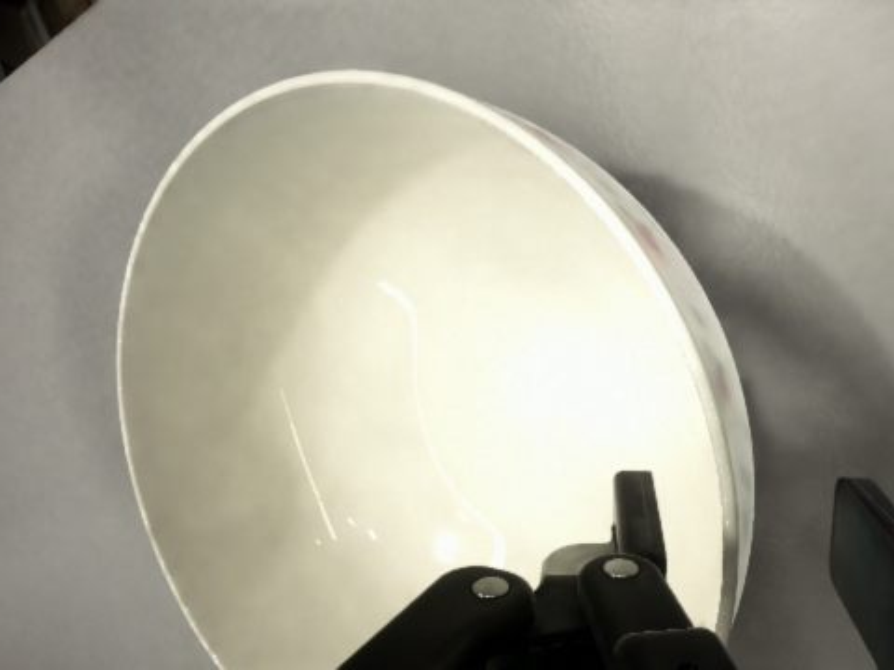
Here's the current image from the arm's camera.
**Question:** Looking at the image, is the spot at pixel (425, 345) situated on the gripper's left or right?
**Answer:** left

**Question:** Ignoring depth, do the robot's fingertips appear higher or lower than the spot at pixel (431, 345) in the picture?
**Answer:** lower

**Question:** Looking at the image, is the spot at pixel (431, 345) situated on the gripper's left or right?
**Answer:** left

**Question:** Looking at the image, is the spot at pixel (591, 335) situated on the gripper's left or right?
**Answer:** left

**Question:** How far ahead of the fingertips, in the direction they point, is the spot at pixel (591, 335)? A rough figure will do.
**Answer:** 7 cm

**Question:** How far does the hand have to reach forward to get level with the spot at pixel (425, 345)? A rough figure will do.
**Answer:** 9 cm

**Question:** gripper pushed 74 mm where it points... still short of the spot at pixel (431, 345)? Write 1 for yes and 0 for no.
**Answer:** 1

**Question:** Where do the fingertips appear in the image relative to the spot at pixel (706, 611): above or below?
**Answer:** above

